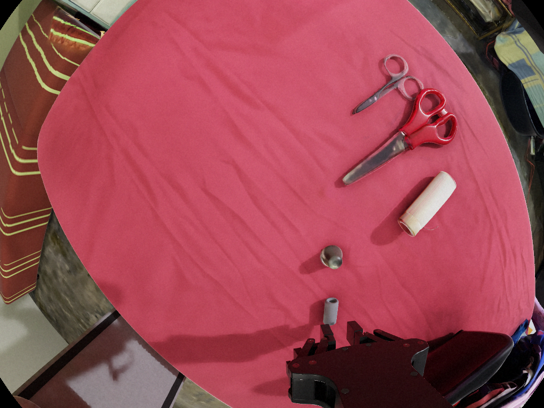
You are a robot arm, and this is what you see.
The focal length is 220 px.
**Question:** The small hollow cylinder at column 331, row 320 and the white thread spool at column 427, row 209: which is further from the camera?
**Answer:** The small hollow cylinder

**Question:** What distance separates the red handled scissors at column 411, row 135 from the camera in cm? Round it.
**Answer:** Approx. 16 cm

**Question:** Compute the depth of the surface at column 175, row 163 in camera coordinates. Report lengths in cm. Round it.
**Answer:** Approx. 18 cm

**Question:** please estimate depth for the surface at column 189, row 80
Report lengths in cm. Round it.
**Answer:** Approx. 17 cm

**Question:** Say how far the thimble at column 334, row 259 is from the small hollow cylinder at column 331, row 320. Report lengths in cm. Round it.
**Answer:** Approx. 6 cm

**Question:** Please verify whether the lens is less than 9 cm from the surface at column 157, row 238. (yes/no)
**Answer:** No

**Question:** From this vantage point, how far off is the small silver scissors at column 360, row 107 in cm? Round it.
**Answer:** Approx. 16 cm

